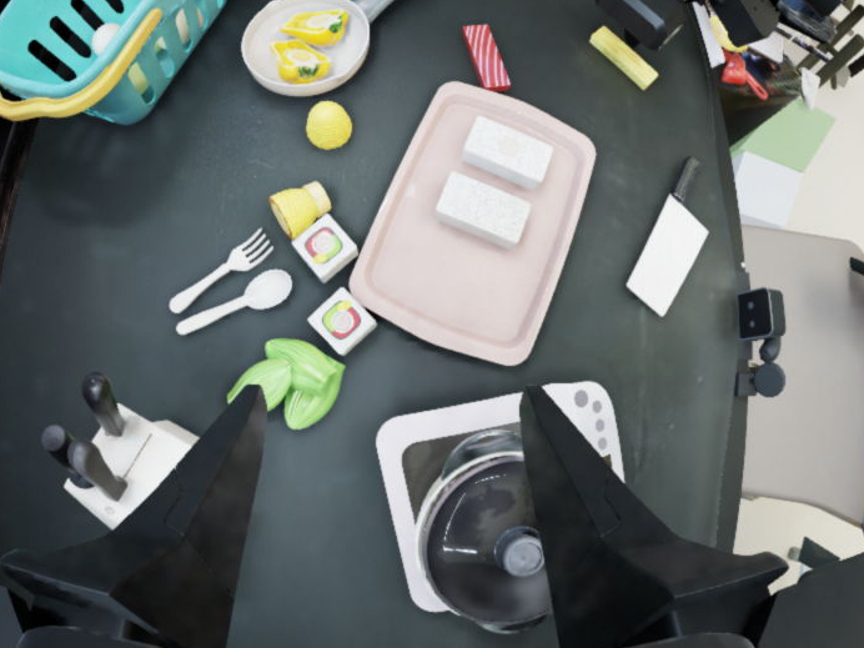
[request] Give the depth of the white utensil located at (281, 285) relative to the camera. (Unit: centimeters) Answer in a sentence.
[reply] The distance from the camera to the white utensil located at (281, 285) is 37.8 centimeters.
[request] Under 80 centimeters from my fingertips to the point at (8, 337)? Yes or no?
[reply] yes
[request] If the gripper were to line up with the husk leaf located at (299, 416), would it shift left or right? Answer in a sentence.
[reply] The husk leaf located at (299, 416) is positioned to the gripper's left.
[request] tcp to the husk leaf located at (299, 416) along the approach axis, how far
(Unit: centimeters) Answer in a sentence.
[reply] In the gripper's forward direction, the gap from the tips to the husk leaf located at (299, 416) measures 14.4 centimeters.
